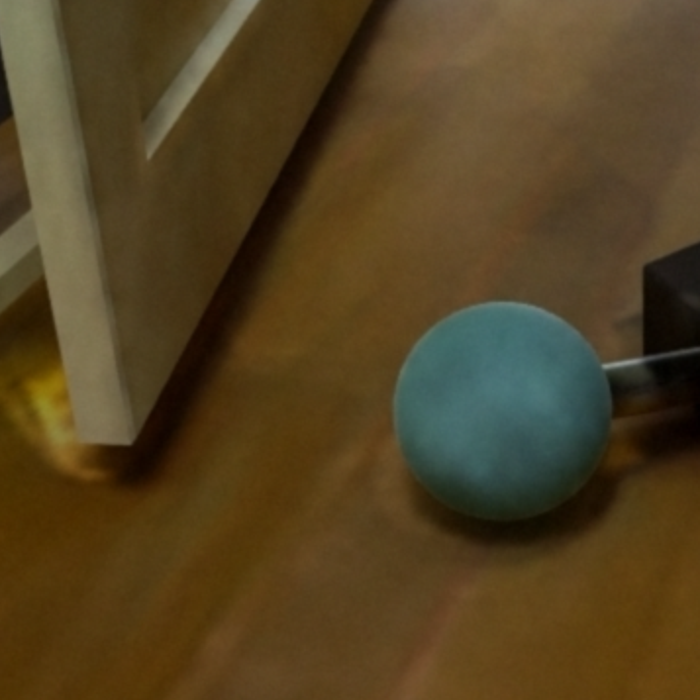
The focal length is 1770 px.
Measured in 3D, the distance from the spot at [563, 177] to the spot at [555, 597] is 25.6 centimetres.
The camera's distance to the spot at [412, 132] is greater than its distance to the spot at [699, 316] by 21.5 centimetres.
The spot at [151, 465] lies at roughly 54.8 centimetres from the camera.
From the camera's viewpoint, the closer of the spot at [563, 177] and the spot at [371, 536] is the spot at [371, 536].
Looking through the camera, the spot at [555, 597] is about 47.8 centimetres away.
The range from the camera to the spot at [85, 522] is 52.6 centimetres.
